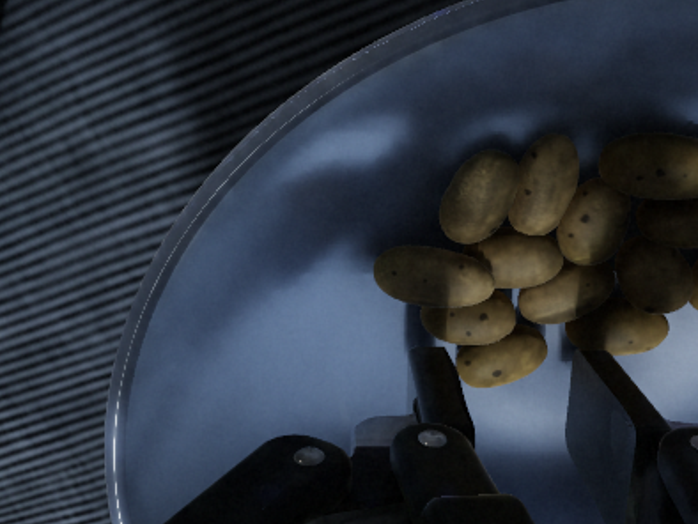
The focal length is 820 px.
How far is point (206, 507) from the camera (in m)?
0.103
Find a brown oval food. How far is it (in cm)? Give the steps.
Position in the image: (496, 172)
Edge pixels: (456, 242), (501, 152)
Span in pixels = √((501 - 456)² + (242 - 152)²) = 101 px
Physical span ≈ 2.0 cm
Depth = focal length · physical span / span in pixels = 820 · 2.0 / 101 = 16.2 cm
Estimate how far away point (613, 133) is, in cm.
15.5
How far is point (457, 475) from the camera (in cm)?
11.0
